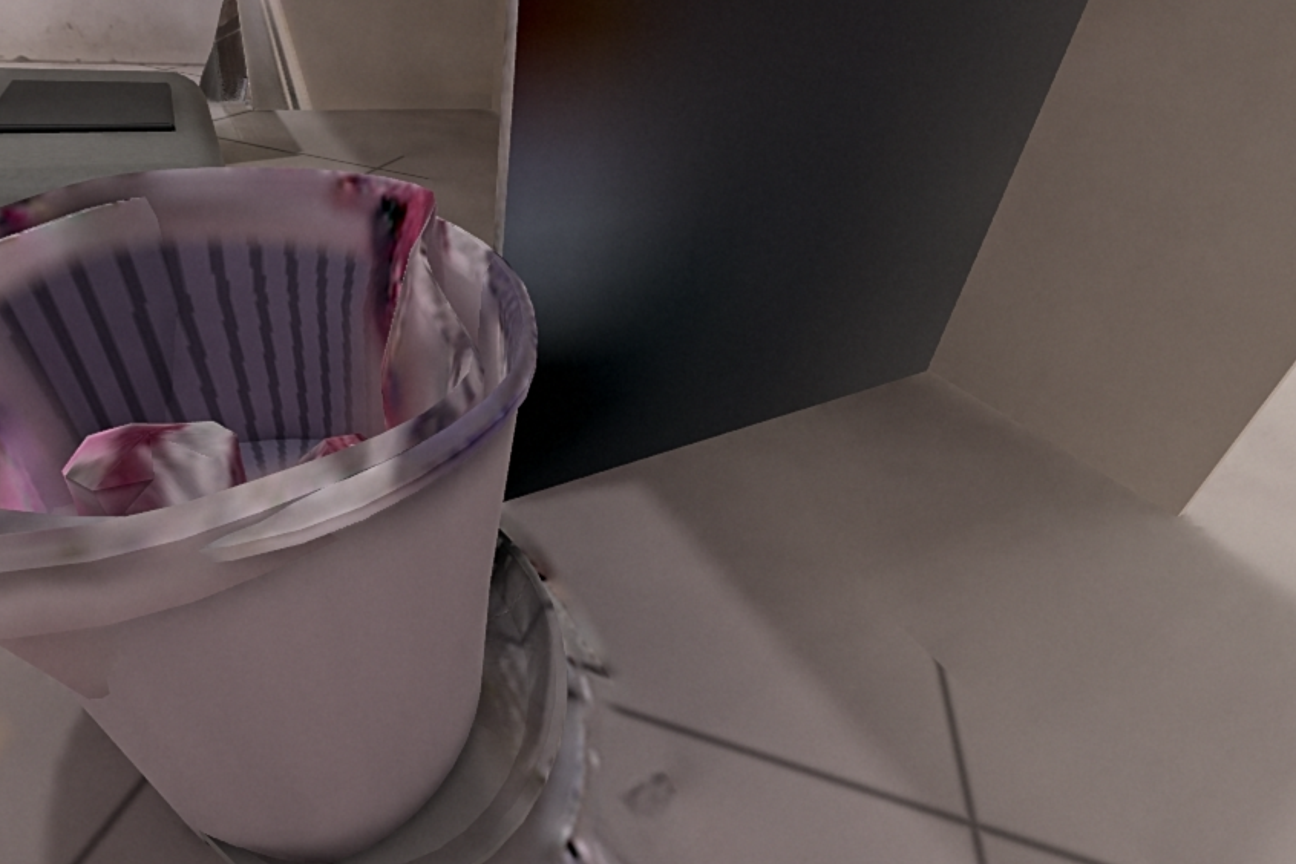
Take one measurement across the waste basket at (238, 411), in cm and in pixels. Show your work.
Physical span ≈ 24.9 cm
Edge pixels: (101, 727), (196, 168)
Span in the image = √((196 - 101)² + (727 - 168)²) = 567 px
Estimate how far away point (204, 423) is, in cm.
31.2
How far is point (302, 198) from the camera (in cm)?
35.3
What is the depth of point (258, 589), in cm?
18.4
